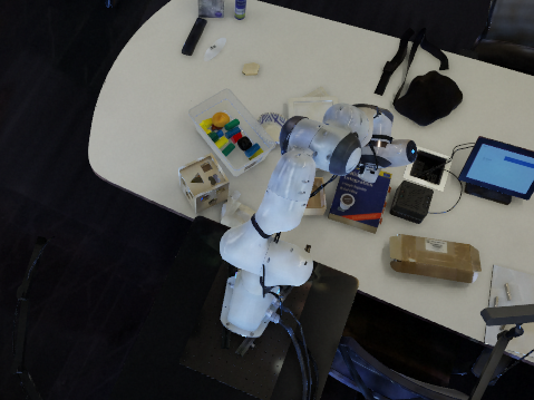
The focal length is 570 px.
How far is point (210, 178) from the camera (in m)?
2.215
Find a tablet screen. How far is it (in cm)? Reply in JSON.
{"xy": [524, 171], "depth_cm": 205.6}
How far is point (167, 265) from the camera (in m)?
2.886
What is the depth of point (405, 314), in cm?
228.3
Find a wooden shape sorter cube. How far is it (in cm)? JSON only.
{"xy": [198, 172], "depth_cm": 209.6}
